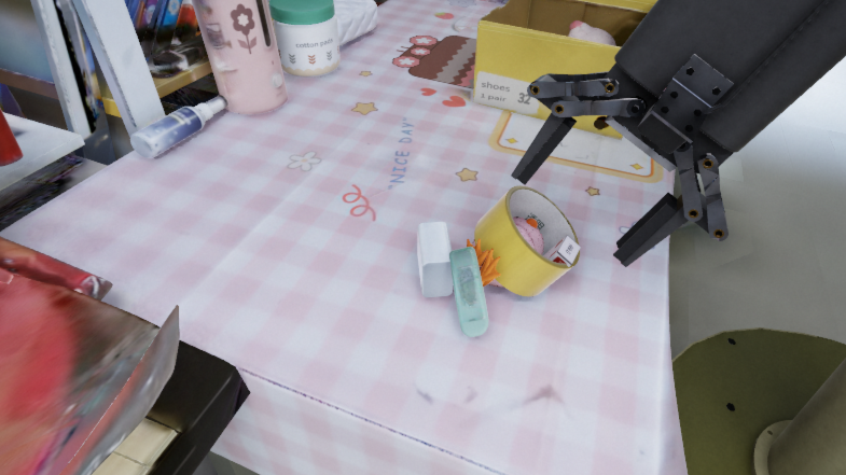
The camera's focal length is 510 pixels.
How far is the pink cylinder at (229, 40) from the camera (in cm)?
58.9
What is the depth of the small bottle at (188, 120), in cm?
59.7
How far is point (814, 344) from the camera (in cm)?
87.0
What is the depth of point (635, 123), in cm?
31.9
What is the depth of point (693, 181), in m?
0.314
